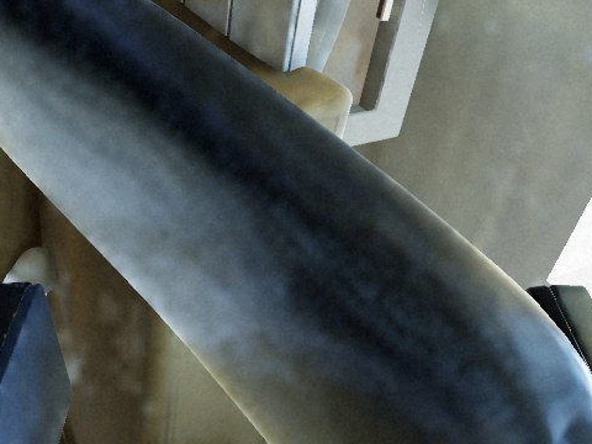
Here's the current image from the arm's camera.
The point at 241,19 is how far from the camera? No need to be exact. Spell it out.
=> Forty-two centimetres
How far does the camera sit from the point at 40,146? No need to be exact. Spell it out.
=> Twelve centimetres
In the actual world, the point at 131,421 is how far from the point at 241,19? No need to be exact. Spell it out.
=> Twenty-nine centimetres
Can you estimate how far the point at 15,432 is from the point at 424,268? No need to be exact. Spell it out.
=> Five centimetres
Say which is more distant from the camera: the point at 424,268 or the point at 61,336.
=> The point at 61,336
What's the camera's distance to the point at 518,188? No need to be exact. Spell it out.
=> Forty-six centimetres
